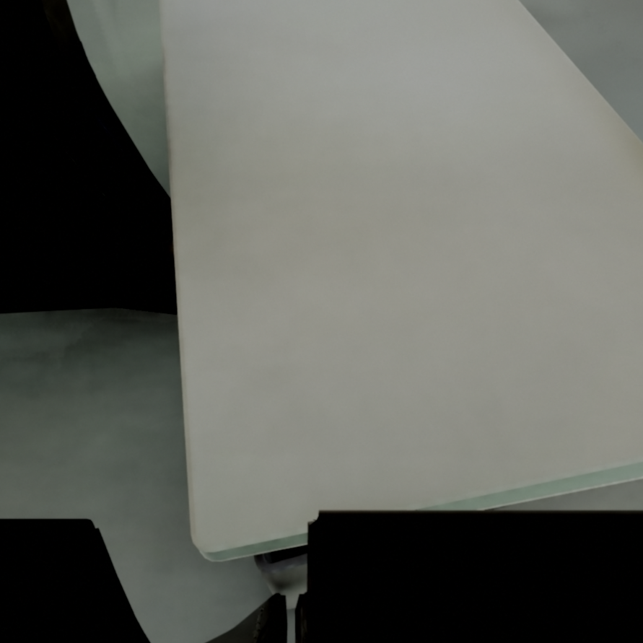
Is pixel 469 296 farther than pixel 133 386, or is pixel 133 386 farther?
pixel 133 386

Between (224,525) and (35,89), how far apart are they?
0.13m

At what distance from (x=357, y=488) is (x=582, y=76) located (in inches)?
6.46

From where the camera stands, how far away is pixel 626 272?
134 mm

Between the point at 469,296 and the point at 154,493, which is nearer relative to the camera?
the point at 469,296

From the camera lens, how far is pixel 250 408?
0.11 meters

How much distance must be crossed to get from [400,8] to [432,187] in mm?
106

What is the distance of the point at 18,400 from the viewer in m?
0.20

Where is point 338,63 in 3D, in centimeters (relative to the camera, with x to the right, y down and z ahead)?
(0.6, -9.1, 19.2)

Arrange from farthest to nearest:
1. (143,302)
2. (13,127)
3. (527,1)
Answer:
(527,1)
(143,302)
(13,127)

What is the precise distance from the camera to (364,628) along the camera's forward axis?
20mm

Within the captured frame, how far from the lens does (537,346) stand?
0.12 metres

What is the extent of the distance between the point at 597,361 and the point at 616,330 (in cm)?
1.1

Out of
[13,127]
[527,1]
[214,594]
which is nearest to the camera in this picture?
[13,127]

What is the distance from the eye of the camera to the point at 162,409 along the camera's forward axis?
195mm

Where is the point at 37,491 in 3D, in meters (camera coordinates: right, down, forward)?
(-0.095, 0.057, 0.179)

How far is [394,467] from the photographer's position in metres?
0.11

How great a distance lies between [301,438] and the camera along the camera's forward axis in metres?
0.11

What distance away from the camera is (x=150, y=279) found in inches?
7.07

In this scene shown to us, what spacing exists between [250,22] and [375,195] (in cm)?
10.8

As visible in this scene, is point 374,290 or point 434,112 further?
point 434,112

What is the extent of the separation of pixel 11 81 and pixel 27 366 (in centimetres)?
11.9

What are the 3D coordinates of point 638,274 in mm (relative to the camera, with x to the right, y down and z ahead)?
(79, -12, 134)
